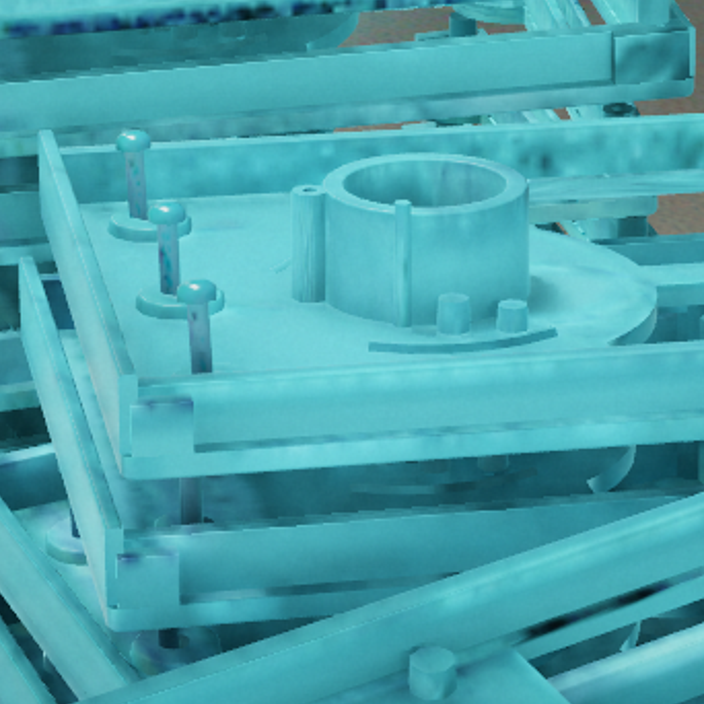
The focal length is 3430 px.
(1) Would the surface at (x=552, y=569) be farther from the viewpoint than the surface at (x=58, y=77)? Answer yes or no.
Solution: No.
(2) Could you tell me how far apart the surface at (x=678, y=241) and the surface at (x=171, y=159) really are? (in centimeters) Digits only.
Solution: 7.2
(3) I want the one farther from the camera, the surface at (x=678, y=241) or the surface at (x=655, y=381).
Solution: surface at (x=678, y=241)
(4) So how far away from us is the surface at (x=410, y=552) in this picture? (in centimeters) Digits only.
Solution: 38.6
